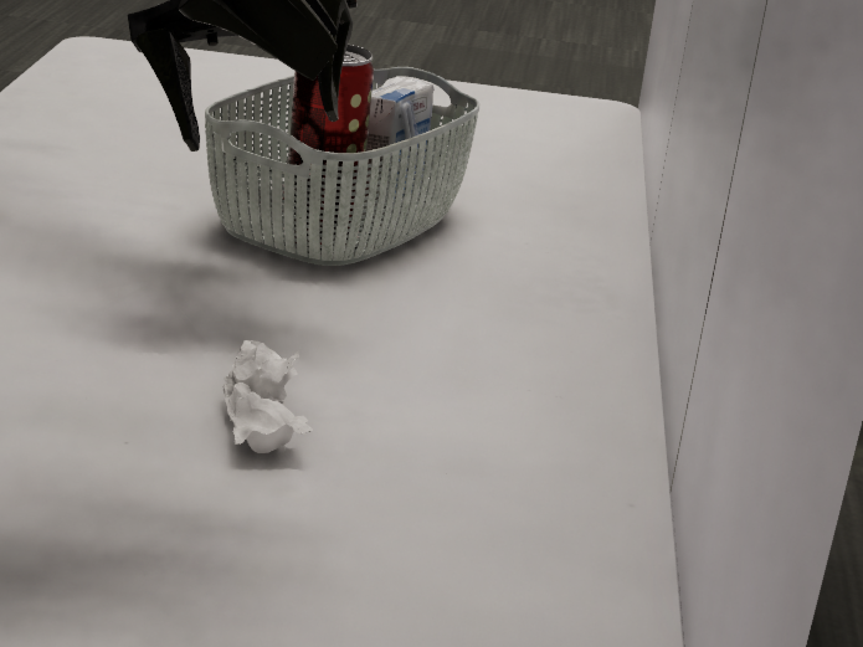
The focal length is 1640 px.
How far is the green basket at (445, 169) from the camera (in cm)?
130.6
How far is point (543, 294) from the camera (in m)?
1.206
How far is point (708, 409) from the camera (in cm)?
85.0
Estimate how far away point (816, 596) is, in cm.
53.1
